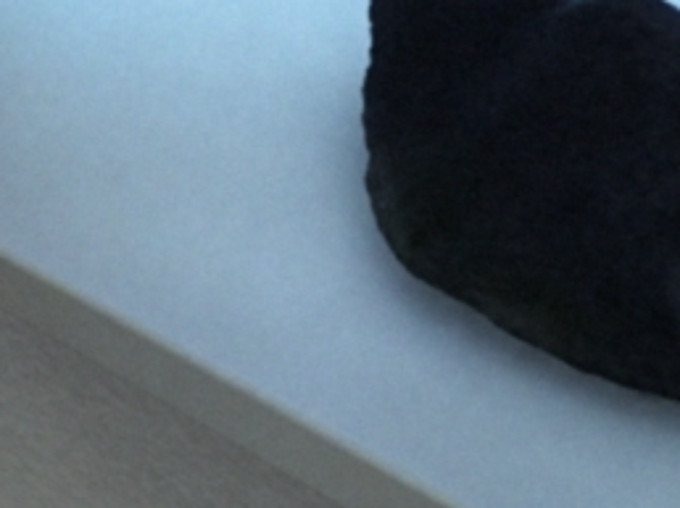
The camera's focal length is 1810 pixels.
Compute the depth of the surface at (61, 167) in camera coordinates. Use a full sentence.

In camera coordinates, the surface at (61, 167) has a depth of 432 mm.

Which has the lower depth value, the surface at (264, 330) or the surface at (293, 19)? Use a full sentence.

Of the surface at (264, 330) and the surface at (293, 19), the shallower in depth is the surface at (264, 330).

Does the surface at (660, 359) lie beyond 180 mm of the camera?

yes

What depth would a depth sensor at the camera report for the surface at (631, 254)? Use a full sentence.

In this image, the depth of the surface at (631, 254) is roughly 365 mm.

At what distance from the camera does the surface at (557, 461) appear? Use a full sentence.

In this image, the depth of the surface at (557, 461) is roughly 352 mm.

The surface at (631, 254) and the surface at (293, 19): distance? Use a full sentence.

The distance separating the surface at (631, 254) and the surface at (293, 19) is roughly 162 mm.

